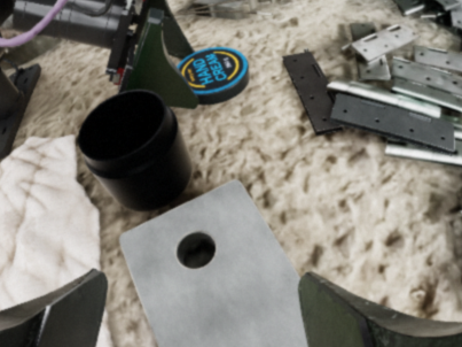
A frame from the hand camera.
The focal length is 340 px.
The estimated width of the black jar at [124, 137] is 78 mm.
